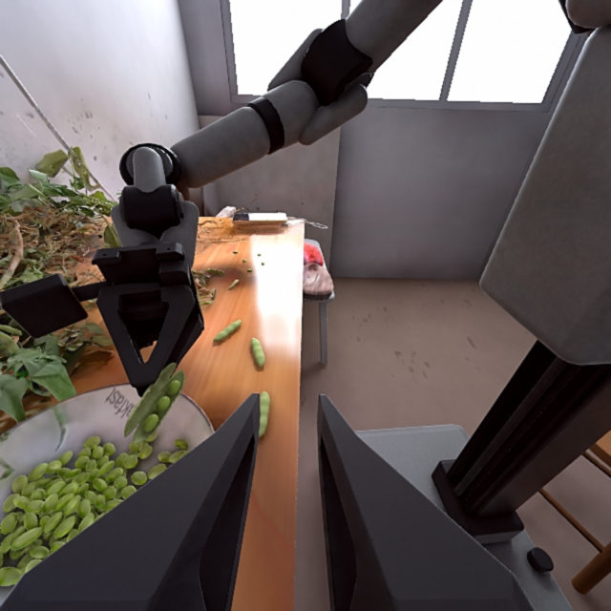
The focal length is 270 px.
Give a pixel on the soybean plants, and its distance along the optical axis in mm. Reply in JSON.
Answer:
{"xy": [35, 190], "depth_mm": 470}

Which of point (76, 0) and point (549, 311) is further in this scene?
point (76, 0)

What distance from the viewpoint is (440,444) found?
842mm

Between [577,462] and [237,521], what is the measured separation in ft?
4.761

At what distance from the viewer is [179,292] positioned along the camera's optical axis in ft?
0.713

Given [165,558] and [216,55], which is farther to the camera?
[216,55]

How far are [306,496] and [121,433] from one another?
0.815 m

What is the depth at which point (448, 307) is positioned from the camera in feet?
5.866

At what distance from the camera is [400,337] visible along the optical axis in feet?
5.036

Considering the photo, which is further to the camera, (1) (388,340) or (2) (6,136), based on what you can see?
(1) (388,340)

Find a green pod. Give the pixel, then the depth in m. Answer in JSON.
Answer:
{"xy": [140, 409], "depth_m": 0.180}

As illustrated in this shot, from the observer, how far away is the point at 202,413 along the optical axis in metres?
0.248

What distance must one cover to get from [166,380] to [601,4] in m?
0.451

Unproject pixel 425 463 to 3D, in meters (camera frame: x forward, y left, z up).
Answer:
(0.795, -0.350, -0.461)

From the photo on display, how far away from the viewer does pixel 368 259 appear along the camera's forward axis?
201.3 cm

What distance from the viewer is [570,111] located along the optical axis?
26.3 centimetres

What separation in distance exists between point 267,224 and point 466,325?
1442mm

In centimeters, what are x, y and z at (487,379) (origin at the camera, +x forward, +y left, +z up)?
(130.0, -86.9, -35.3)

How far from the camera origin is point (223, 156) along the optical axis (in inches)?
13.19
